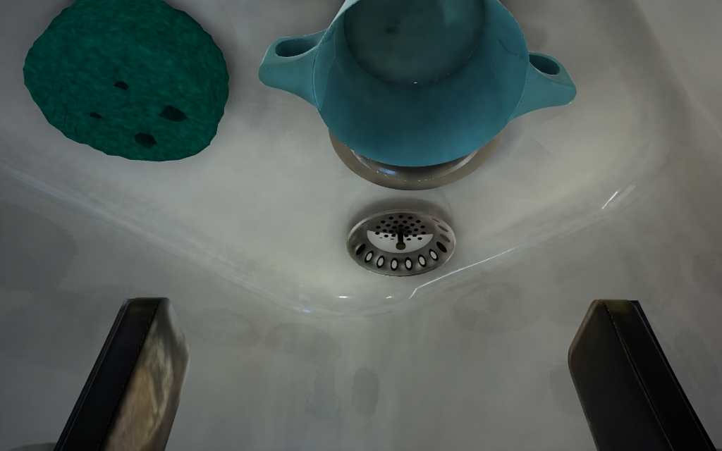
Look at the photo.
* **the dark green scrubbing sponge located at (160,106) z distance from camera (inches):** 10.2
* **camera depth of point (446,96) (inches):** 10.5
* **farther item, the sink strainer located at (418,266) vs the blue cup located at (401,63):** sink strainer
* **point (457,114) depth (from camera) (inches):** 10.2
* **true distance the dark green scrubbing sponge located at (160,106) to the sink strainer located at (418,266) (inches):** 9.6
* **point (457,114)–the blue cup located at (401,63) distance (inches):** 1.7
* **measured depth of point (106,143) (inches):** 11.1
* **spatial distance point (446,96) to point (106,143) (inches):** 7.8
